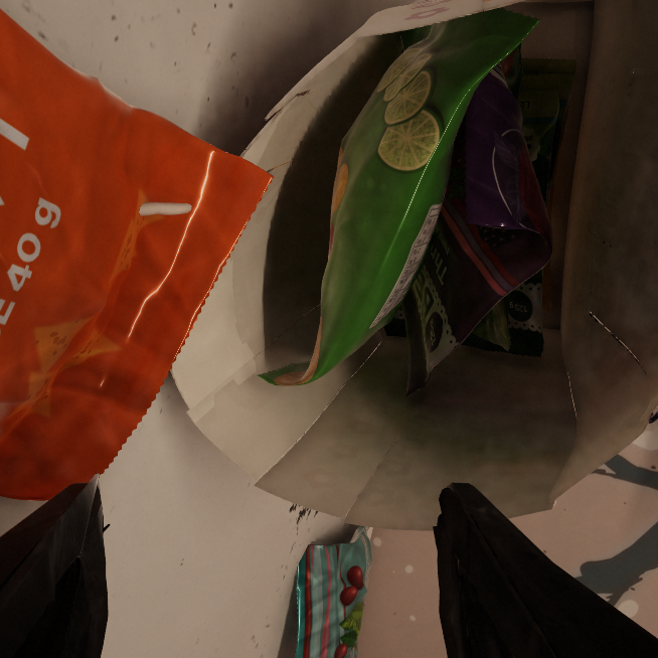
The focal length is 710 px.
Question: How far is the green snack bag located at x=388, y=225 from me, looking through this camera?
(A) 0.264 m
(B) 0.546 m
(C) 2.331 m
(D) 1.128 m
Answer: A

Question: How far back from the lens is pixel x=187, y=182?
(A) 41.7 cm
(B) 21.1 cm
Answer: B

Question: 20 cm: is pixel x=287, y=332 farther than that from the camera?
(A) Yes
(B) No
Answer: A

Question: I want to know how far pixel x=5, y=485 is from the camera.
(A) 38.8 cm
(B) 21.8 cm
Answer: B

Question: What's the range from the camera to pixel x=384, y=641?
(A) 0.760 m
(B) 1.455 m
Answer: A

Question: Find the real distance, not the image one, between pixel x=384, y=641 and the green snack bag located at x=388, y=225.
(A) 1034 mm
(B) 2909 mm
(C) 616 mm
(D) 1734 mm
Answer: C

